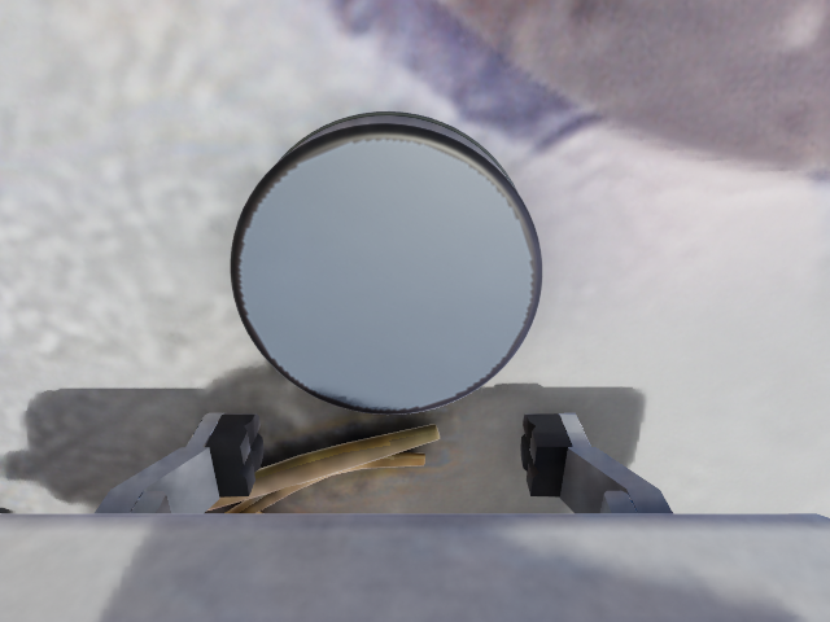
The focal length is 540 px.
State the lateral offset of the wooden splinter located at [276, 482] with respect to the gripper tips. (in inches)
1.6 in to the left.
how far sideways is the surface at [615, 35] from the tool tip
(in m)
0.057 m to the right.
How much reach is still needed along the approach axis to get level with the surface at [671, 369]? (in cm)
About 2.1 cm.
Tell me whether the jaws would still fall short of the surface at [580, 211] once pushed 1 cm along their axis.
Yes.
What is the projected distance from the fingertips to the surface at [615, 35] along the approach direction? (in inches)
About 0.8 in.
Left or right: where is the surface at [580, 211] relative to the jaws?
Right.
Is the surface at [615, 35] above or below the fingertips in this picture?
Above.
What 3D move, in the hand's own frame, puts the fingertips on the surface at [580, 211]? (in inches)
2.1 in to the right, 2.4 in up and 0.8 in forward.
